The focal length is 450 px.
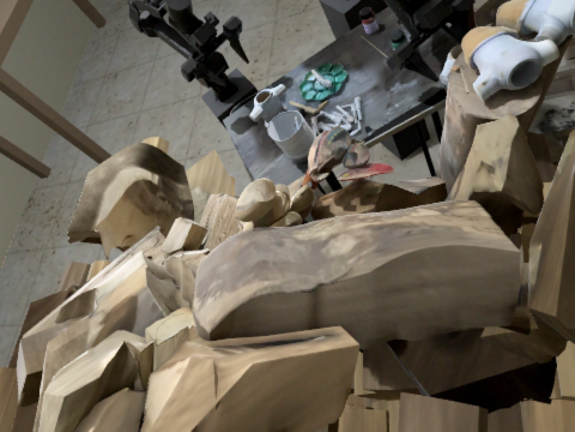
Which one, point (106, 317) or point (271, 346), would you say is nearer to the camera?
point (271, 346)

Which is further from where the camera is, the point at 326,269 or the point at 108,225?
the point at 108,225

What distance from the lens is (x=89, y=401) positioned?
0.650 metres

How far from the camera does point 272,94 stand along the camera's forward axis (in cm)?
105.3

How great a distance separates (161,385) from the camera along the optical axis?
2.027ft

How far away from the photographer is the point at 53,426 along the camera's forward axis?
2.122ft

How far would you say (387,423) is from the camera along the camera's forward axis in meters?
1.125

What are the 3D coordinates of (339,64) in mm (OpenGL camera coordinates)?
(131, 384, -1150)

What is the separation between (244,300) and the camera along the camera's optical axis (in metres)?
0.637

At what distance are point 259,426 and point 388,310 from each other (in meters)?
0.234

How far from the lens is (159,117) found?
8.450 feet

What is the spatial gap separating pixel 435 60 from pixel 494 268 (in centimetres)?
57.6

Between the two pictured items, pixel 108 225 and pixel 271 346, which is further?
pixel 108 225

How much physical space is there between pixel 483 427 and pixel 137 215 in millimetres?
971

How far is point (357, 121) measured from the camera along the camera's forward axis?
1026 mm

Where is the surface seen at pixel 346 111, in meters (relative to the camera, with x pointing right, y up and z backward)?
(0.138, 0.246, -1.067)

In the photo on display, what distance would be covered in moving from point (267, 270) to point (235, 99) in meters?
0.771
